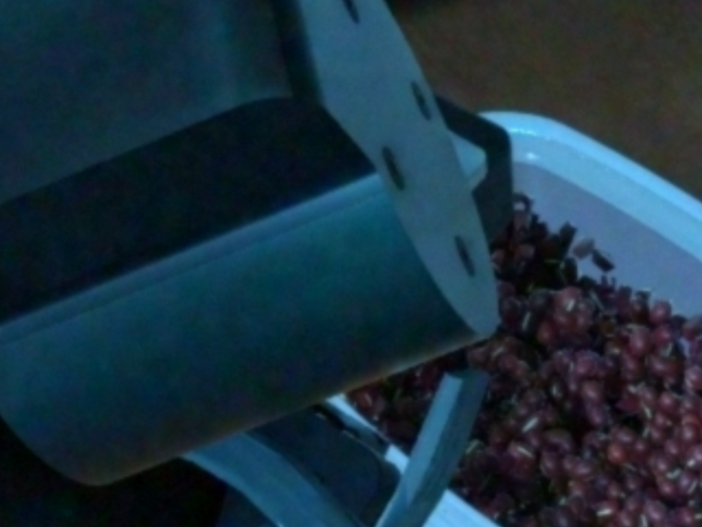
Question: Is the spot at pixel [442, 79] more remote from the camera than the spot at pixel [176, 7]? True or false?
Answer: True

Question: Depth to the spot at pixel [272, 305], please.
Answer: 8.0 inches

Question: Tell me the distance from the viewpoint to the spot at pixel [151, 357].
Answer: 8.1 inches

